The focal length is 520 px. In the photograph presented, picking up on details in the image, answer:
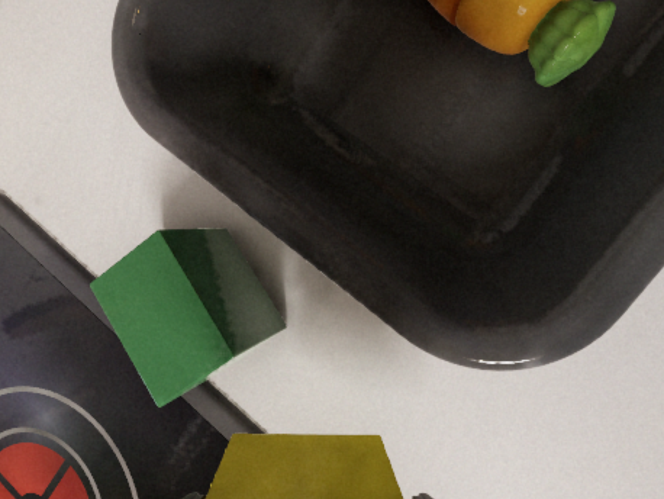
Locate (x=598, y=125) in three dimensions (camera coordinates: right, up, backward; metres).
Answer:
(0.095, 0.045, -0.184)

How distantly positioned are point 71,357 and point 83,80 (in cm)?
9.6

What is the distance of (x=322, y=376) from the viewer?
15.8cm

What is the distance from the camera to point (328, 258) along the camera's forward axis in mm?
150

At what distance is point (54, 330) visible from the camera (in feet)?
0.590

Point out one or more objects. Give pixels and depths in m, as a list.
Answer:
- green block (152, 302): 0.130 m

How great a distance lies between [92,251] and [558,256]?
153 mm

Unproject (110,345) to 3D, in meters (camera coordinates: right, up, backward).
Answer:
(-0.074, -0.032, -0.174)

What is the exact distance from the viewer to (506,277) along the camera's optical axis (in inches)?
6.68

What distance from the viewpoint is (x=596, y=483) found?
13.9 centimetres

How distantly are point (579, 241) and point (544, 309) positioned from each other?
2.5cm

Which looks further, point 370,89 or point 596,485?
point 370,89

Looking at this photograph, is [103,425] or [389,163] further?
[389,163]

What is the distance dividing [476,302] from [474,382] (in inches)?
0.92

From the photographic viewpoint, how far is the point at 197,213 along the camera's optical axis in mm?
167

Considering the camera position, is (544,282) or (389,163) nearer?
(544,282)

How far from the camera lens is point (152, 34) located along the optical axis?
0.559 feet

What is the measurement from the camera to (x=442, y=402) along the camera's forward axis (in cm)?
14.9
